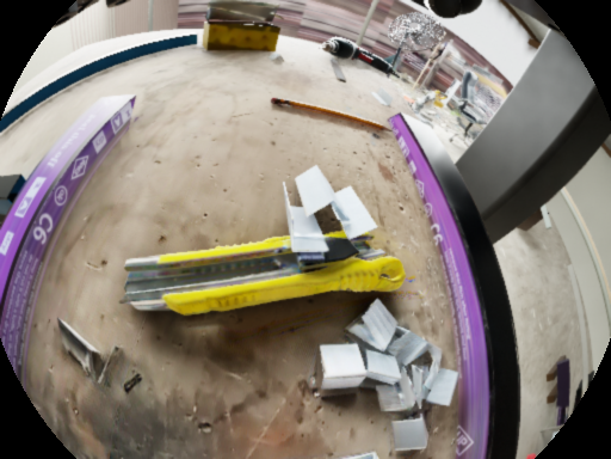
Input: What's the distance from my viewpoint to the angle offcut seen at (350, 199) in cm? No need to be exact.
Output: Its depth is about 15cm.
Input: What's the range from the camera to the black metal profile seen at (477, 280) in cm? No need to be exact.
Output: It's about 12cm away.
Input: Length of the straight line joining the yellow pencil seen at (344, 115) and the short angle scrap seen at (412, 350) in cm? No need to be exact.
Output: Approximately 24cm.
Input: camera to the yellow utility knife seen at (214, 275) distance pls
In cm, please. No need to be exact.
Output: It's about 10cm away.
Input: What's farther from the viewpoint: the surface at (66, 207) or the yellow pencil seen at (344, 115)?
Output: The yellow pencil seen at (344, 115) sits farther back.
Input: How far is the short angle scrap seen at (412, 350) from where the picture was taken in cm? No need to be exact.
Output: Approximately 10cm.
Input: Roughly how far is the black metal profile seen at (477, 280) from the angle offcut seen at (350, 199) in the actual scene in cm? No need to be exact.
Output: Roughly 11cm in a straight line.
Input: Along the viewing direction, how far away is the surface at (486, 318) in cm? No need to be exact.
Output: The surface at (486, 318) sits about 11cm away.
